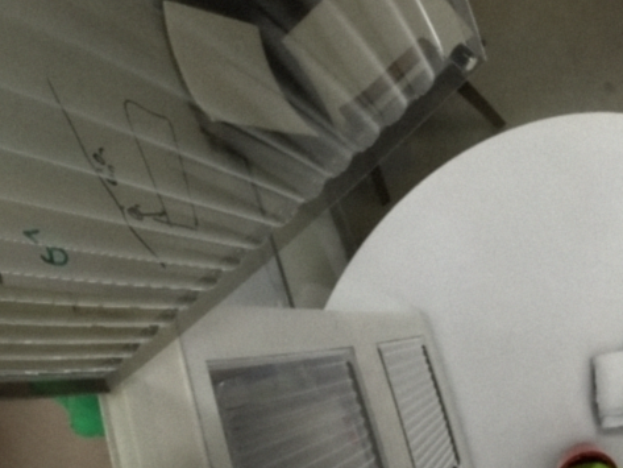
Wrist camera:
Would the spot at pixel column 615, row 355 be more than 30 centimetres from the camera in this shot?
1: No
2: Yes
2
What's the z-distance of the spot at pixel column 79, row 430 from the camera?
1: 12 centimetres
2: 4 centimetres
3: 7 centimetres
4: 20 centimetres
4
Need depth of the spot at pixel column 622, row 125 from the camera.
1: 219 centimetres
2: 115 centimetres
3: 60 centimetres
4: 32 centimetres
3
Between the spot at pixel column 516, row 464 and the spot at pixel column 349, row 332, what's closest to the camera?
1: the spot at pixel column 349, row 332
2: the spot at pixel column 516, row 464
1
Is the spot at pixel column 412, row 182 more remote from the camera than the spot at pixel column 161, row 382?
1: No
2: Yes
2
